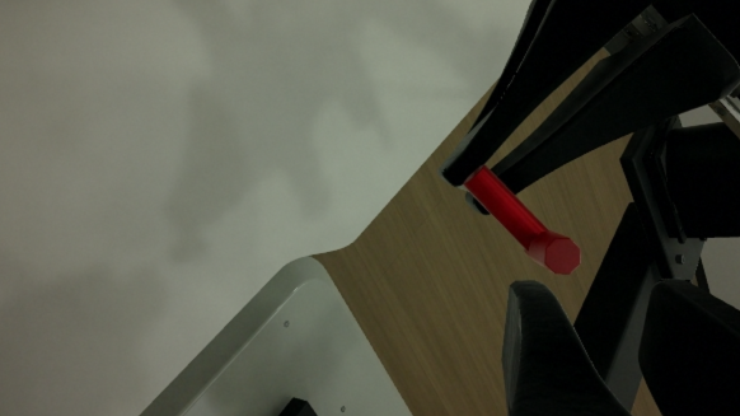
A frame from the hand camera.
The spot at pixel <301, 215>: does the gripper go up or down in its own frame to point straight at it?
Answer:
Down
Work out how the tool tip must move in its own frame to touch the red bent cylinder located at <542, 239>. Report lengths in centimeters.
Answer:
0.1 cm left, then 0.1 cm up, then 3.4 cm forward
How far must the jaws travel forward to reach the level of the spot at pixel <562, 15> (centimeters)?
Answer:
Approx. 6.0 cm
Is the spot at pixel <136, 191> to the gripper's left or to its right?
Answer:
Left
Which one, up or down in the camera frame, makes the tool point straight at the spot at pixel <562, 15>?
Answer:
Up
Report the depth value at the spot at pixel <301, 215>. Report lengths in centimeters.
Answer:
Approx. 34.6 cm
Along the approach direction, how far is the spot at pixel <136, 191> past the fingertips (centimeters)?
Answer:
Approx. 15.5 cm
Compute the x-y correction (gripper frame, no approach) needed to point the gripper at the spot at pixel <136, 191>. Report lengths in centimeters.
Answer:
15.8 cm left, then 3.4 cm down
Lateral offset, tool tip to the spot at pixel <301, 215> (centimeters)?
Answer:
8.9 cm left
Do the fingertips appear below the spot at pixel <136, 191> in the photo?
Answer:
Yes
